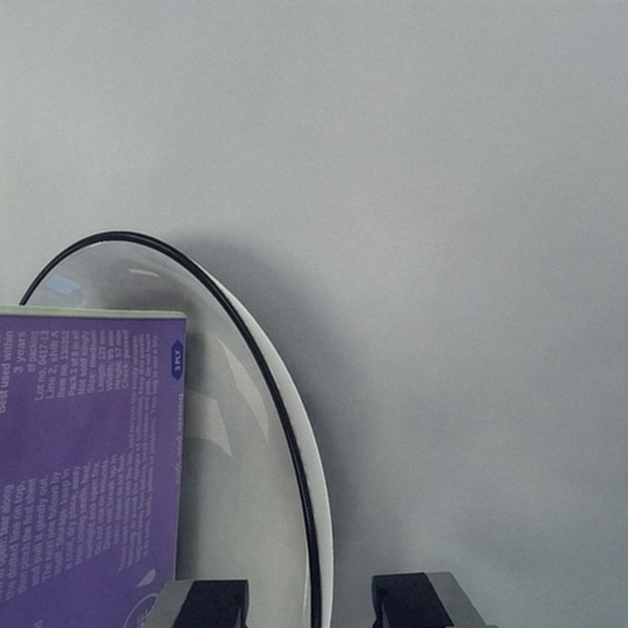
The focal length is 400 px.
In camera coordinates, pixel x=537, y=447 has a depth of 0.092 m.
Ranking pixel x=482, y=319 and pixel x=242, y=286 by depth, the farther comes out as pixel x=242, y=286.
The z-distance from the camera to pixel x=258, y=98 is 0.147 m.
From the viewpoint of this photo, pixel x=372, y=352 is 0.116 m away.
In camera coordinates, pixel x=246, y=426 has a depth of 0.128 m.
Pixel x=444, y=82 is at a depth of 0.109 m.
